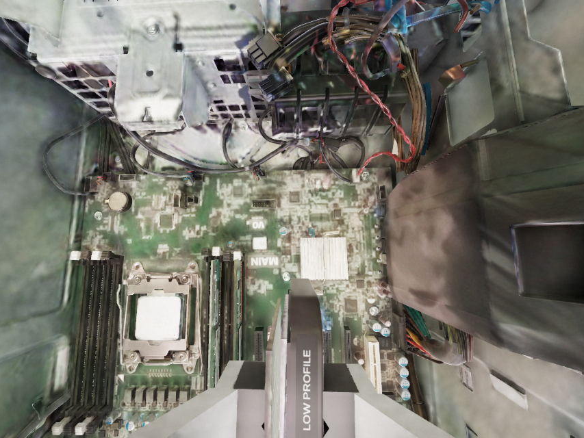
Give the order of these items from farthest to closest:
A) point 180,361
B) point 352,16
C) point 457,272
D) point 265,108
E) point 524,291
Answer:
point 265,108, point 180,361, point 352,16, point 457,272, point 524,291

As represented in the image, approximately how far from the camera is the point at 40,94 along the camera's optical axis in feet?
0.604

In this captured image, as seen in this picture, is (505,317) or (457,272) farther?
(457,272)

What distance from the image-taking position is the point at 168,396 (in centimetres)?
19.5

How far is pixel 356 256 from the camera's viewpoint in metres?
0.219

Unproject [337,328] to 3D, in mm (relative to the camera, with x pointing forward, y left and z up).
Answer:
(210, -42, -102)

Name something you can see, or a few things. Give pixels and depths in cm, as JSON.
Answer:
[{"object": "ram stick", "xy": [235, 352], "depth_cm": 17.6}, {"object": "gpu", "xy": [293, 355], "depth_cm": 6.0}, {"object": "green memory stick", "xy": [214, 278], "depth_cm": 18.9}, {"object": "silver cpu chip", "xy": [161, 324], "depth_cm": 20.1}]

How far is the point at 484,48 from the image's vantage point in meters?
0.130

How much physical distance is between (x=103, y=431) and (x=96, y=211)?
0.208m

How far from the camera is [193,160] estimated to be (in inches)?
9.44

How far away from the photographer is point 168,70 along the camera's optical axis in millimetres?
155

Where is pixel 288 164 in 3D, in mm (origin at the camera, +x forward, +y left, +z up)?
(240, 5, 59)

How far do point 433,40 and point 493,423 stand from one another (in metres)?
0.243

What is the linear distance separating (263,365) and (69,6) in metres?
0.276

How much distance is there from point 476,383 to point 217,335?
18.7 cm

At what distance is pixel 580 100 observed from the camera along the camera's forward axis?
0.140 metres

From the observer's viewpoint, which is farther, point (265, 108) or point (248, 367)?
point (265, 108)

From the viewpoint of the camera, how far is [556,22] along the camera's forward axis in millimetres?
151
